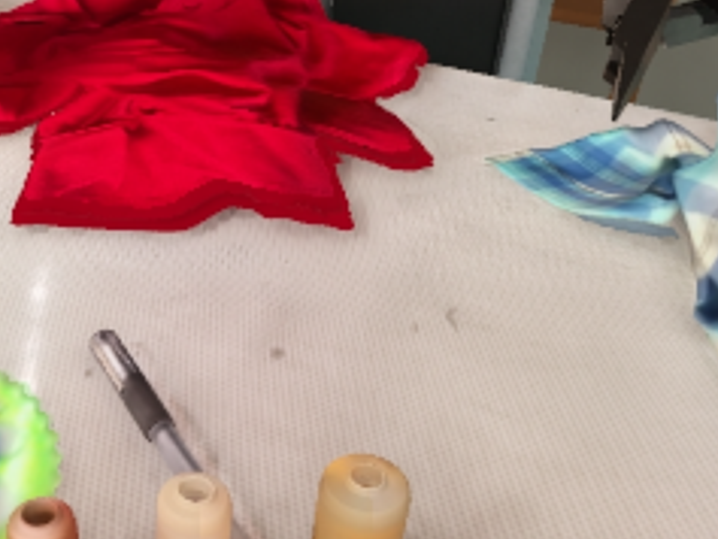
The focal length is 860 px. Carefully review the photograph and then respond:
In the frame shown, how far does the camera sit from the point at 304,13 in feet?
2.33

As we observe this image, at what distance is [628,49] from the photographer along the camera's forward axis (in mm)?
321

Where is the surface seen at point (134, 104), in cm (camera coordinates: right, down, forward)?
(-15.1, -11.1, 57.4)

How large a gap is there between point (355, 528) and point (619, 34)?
0.646 feet

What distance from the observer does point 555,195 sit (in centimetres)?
53.9

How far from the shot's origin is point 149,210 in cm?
46.3

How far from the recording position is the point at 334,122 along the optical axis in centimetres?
58.3

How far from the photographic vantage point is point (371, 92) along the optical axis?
2.132 ft

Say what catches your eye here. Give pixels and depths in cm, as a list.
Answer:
- green scalloped disc (22, 449): 30.2 cm
- red cloth garment (213, 16): 69.0 cm

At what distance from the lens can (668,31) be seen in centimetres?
36.0

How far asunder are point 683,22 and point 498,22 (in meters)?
0.45

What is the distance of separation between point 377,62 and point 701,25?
0.34m

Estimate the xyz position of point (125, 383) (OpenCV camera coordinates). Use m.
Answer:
(-0.092, 0.045, 0.330)

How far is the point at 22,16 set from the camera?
0.66m
